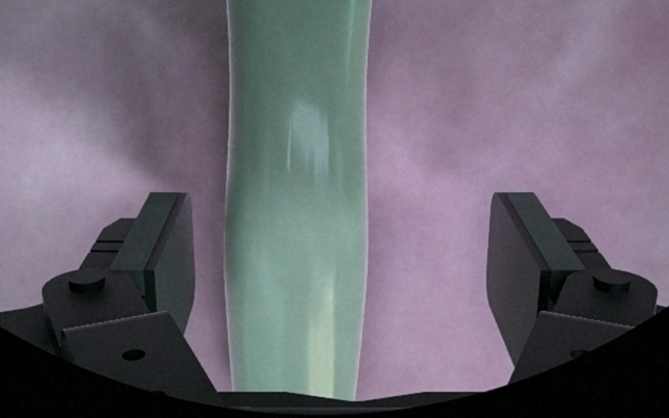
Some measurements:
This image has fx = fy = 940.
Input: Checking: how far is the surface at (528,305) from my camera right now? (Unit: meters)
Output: 0.143 m
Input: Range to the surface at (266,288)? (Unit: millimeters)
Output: 164 mm
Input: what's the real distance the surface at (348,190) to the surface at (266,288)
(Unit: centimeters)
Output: 2.4 cm
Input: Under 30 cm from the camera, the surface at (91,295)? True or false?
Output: true
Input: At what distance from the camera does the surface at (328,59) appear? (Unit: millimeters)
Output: 143 mm
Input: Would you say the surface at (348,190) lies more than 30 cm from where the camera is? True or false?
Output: false
